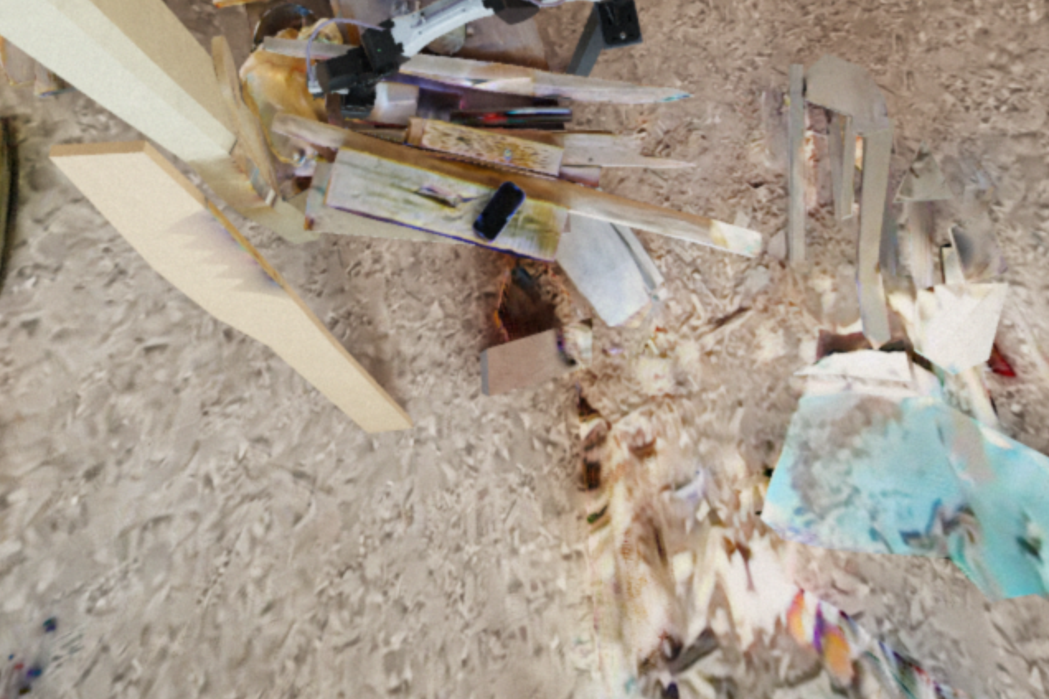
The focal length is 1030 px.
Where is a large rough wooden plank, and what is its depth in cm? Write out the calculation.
Position in the image: (449, 208)
Edges: (330, 176), (560, 238)
Apparent span = √((560 − 330)² + (238 − 176)²) = 238 px
Actual span ≈ 45.3 cm
Depth = focal length × actual span / apparent span = 1030 × 45.3 / 238 = 196.0 cm
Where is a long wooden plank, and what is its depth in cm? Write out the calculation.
Position in the image: (736, 244)
Edges: (273, 119), (760, 246)
Apparent span = √((760 − 273)² + (246 − 119)²) = 503 px
Actual span ≈ 96.7 cm
Depth = focal length × actual span / apparent span = 1030 × 96.7 / 503 = 198.0 cm
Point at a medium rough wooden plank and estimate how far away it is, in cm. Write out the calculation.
Position in the image: (446, 137)
Edges: (405, 128), (562, 161)
Apparent span = √((562 − 405)² + (161 − 128)²) = 160 px
Actual span ≈ 31.2 cm
Depth = focal length × actual span / apparent span = 1030 × 31.2 / 160 = 200.8 cm
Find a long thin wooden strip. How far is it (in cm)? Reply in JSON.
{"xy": [515, 83], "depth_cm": 204.2}
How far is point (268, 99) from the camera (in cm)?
206.5
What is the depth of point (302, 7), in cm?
212.8
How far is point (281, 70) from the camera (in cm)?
208.2
